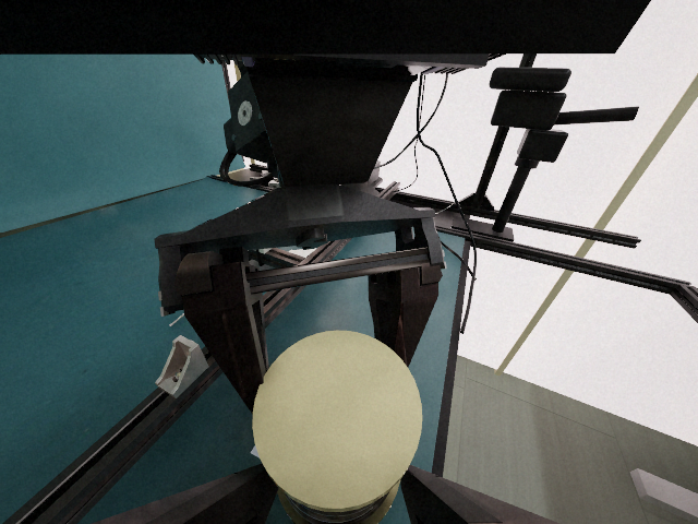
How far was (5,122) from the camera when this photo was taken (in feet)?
1.26

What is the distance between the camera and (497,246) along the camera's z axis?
0.45m

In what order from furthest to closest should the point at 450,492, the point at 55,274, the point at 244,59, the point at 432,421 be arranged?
the point at 55,274, the point at 432,421, the point at 450,492, the point at 244,59

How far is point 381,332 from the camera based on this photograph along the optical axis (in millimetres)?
179

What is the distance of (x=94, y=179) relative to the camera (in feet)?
1.61

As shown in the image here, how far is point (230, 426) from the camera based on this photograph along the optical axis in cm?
19.7

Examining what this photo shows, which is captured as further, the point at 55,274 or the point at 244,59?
the point at 55,274

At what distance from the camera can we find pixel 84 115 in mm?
458

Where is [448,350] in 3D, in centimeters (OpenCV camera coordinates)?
(10.7, 9.5, 26.6)

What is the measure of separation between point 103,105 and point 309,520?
718 millimetres

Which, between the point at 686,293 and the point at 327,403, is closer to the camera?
the point at 327,403

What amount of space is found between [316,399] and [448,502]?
0.06 metres

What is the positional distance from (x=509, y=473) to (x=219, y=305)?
108.0 cm

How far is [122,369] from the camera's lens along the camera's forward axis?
0.23 m

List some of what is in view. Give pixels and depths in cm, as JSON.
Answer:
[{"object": "cream cylinder", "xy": [351, 394], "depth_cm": 12.1}]

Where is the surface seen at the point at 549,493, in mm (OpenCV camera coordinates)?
(596, 690, 737)

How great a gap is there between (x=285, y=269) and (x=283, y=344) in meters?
0.16

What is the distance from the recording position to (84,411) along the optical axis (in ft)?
0.66
